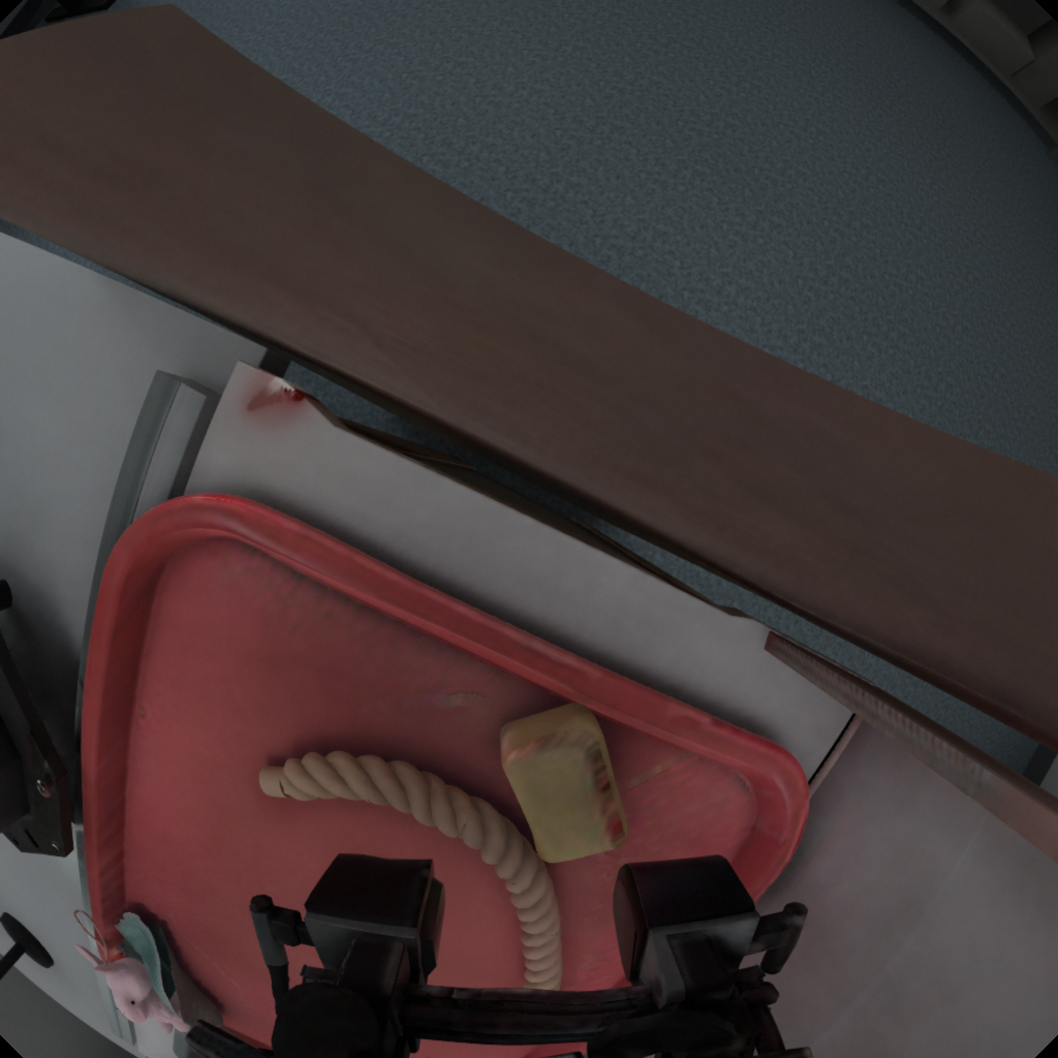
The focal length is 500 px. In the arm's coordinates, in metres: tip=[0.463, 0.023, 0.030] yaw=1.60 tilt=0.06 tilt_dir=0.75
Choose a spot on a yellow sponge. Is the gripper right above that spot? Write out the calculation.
Yellow sponge: pixel (539, 761)
Going straight down, the gripper lands at: (527, 819)
Offset right in the picture ≈ 0.003 m
Offset up in the picture ≈ 0.025 m
Picture right, in the arm's axes = (cos(yaw), sin(yaw)) = (cos(1.60), sin(1.60)) = (-0.029, 1.000)
Picture up, in the arm's axes = (-sin(yaw), cos(yaw)) = (-1.000, -0.029)
Move = offset right * picture right + offset up * picture up = 0.003 * (-0.029, 1.000) + 0.025 * (-1.000, -0.029) = (-0.025, 0.002) m
Target = tip + move = (0.463, 0.023) + (-0.025, 0.002) = (0.438, 0.025) m
Length of the move = sqrt((-0.025)^2 + 0.002^2) = 0.025 m
Lined up (within 0.02 m)? 0.025 >= 0.02, so no
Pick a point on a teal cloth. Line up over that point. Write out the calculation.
Teal cloth: pixel (153, 943)
Going straight down, the gripper lands at: (527, 819)
Offset right in the picture ≈ -0.216 m
Offset up in the picture ≈ -0.150 m
Picture right, in the arm's axes = (cos(yaw), sin(yaw)) = (cos(1.60), sin(1.60)) = (-0.029, 1.000)
Picture up, in the arm's axes = (-sin(yaw), cos(yaw)) = (-1.000, -0.029)
Move = offset right * picture right + offset up * picture up = -0.216 * (-0.029, 1.000) + (-0.150) * (-1.000, -0.029) = (0.156, -0.212) m
Target = tip + move = (0.463, 0.023) + (0.156, -0.212) = (0.619, -0.189) m
Length of the move = sqrt(0.156^2 + (-0.212)^2) = 0.263 m
Lined up before moving (within 0.02 m)? 0.263 >= 0.02, so no
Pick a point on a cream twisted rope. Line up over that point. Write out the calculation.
Cream twisted rope: pixel (303, 776)
Going straight down, the gripper lands at: (527, 819)
Offset right in the picture ≈ -0.078 m
Offset up in the picture ≈ 0.005 m
Picture right, in the arm's axes = (cos(yaw), sin(yaw)) = (cos(1.60), sin(1.60)) = (-0.029, 1.000)
Picture up, in the arm's axes = (-sin(yaw), cos(yaw)) = (-1.000, -0.029)
Move = offset right * picture right + offset up * picture up = -0.078 * (-0.029, 1.000) + 0.005 * (-1.000, -0.029) = (-0.003, -0.078) m
Target = tip + move = (0.463, 0.023) + (-0.003, -0.078) = (0.460, -0.055) m
Length of the move = sqrt((-0.003)^2 + (-0.078)^2) = 0.078 m
Lined up before moving (within 0.02 m)? 0.078 >= 0.02, so no
